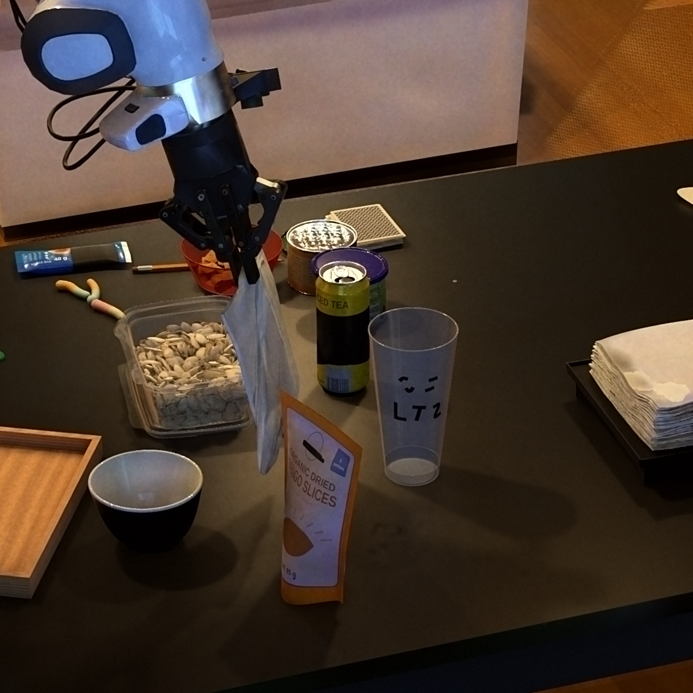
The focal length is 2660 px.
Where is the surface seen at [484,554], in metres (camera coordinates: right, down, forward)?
(0.138, 0.209, 2.665)

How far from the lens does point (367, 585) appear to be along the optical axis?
261.9 centimetres

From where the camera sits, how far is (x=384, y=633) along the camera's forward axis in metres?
2.549

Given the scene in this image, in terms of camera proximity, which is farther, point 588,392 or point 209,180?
point 588,392

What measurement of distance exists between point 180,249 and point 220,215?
2.204 feet

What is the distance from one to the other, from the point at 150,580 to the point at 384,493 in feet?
0.922

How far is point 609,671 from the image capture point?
2.661 m

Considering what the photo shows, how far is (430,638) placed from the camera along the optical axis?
8.335 ft

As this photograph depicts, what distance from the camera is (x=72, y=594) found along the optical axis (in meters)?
2.608

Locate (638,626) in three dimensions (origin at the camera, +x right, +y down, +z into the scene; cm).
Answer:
(29.1, 27.9, 264.6)

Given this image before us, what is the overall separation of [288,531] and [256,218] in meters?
0.832

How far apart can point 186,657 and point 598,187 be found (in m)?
1.119

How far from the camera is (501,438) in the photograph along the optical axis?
2860mm

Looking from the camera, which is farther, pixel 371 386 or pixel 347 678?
pixel 371 386

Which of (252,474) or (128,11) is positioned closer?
(128,11)

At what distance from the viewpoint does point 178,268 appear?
3.200 meters

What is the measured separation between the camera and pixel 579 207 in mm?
3349
